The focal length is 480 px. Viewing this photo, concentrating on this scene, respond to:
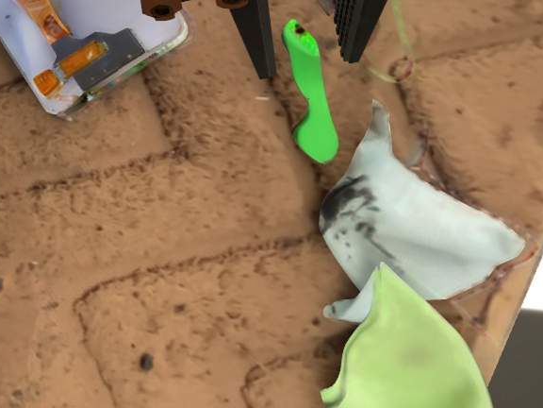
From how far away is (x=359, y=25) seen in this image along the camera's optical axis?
16.5 centimetres

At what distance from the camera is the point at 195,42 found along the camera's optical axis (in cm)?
22.7

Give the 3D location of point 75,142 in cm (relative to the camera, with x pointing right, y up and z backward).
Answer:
(-9.0, 2.8, -22.5)

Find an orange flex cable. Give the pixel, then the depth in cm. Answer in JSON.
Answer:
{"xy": [41, 12], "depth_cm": 22.6}

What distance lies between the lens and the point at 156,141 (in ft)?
0.729

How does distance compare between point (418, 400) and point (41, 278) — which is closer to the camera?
point (418, 400)

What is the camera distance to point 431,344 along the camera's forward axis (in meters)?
0.192

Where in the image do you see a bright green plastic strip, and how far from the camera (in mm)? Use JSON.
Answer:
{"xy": [320, 146], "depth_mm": 213}

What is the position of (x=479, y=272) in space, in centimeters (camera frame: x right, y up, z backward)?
(8.8, -2.9, -20.0)

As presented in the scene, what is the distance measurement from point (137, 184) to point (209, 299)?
0.202ft

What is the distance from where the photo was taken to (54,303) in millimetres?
216

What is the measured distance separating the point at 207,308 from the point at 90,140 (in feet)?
0.308

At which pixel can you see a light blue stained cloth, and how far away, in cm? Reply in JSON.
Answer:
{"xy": [371, 226], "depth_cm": 18.9}

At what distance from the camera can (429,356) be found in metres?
0.192

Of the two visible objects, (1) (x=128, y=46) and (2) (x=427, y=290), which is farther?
(1) (x=128, y=46)

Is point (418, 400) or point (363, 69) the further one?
point (363, 69)

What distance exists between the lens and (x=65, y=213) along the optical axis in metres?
0.221

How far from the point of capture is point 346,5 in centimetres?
16.6

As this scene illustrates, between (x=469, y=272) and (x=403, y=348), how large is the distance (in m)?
0.043

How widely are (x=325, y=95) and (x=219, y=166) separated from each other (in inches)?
2.28
